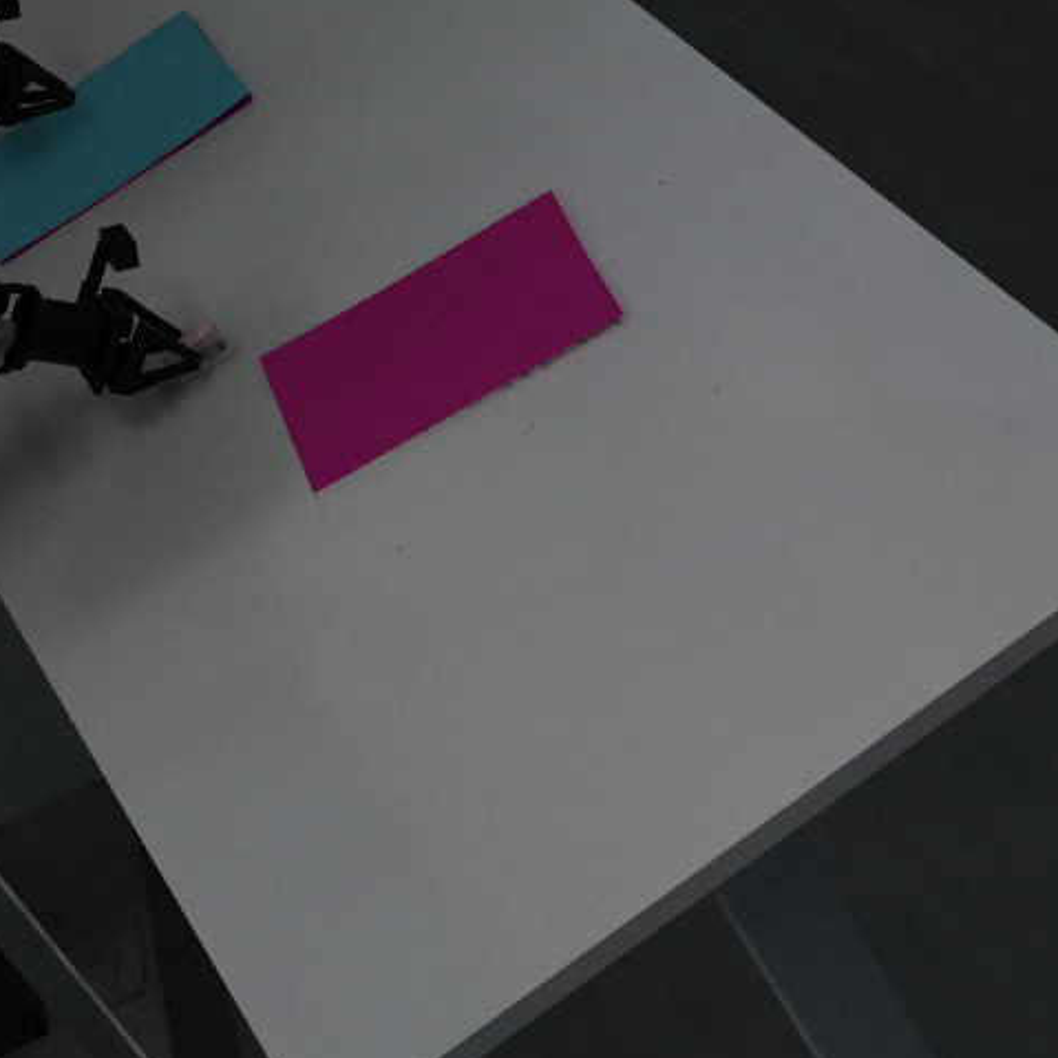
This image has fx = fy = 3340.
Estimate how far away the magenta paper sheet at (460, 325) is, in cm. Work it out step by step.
Physical size ≈ 30.3 cm
Endpoints: (286, 426), (587, 253)
Size in pixels = √((587 − 286)² + (426 − 253)²) = 347 px
Depth = focal length × physical size ÷ size in pixels = 3340 × 30.3 ÷ 347 = 291.6 cm
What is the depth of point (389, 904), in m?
2.44
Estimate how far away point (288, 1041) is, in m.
2.38
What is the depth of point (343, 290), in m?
3.04
